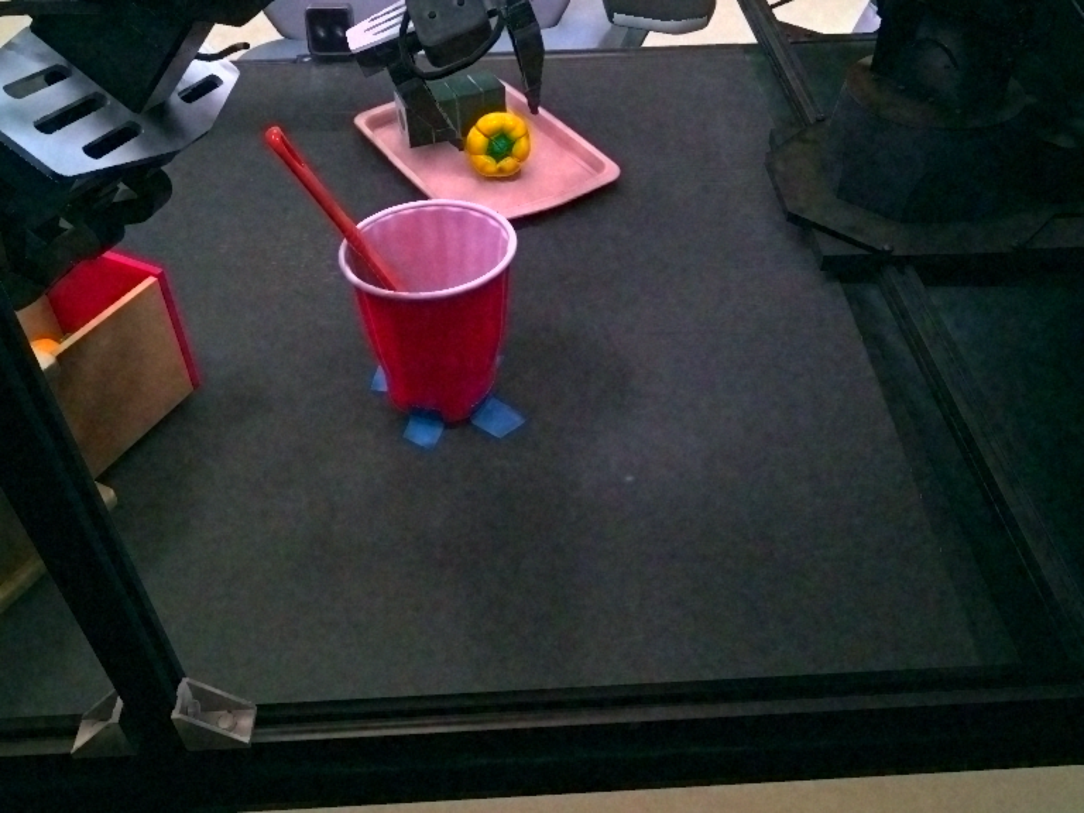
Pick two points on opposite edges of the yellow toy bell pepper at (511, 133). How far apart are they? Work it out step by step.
Physical size ≈ 4.4 cm
Opposite edges: (487, 114), (530, 149)
Size in the image = sqrt((530 - 487)^2 + (149 - 114)^2) = 55 px
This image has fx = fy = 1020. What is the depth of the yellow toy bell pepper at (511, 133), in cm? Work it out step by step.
Depth = focal length * physical size / size in the image = 1020 * 4.4 / 55 = 81.6 cm
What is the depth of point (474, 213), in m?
0.606
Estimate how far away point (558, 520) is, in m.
0.570
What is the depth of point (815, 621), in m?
0.518
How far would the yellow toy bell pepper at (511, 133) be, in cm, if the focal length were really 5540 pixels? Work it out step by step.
Depth = focal length * physical size / size in the image = 5540 * 4.4 / 55 = 443.2 cm
